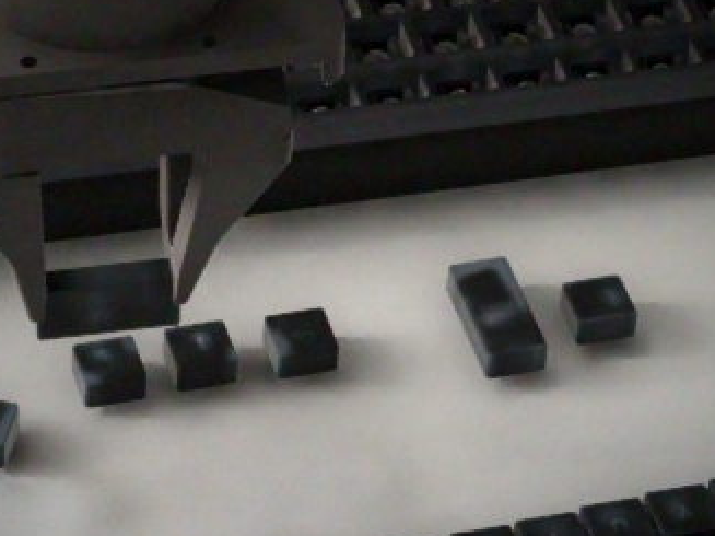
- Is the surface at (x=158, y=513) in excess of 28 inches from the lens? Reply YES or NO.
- YES
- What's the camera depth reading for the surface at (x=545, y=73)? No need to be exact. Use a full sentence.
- The camera is separated from the surface at (x=545, y=73) by 46 inches.
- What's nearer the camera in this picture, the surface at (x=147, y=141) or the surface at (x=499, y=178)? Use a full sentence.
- Measured from the camera, the closer of the surface at (x=147, y=141) and the surface at (x=499, y=178) is the surface at (x=147, y=141).
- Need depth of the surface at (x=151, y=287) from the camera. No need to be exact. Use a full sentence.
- Measured from the camera, the surface at (x=151, y=287) is 42 inches away.
